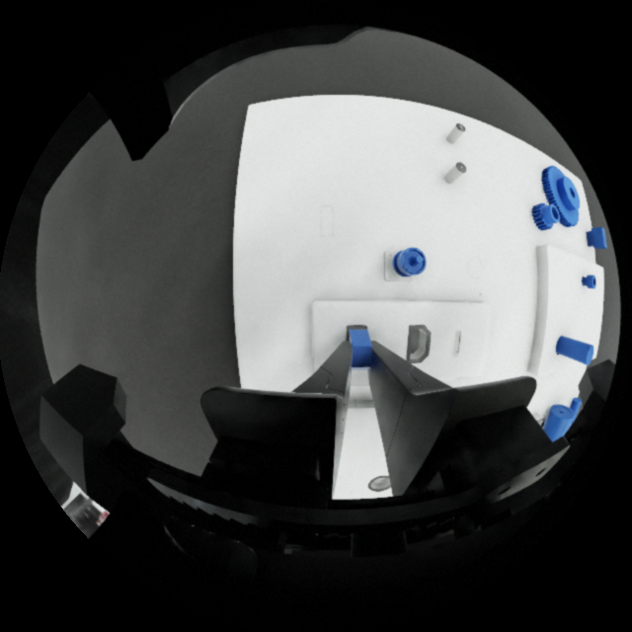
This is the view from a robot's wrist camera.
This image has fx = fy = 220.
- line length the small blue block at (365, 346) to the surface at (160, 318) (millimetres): 156
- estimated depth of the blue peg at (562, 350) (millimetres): 95
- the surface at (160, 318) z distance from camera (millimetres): 146
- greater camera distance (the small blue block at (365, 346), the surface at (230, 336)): surface at (230, 336)
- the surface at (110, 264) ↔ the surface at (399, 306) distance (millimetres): 256
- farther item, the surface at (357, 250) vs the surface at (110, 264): surface at (110, 264)
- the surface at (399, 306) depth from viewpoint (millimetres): 116
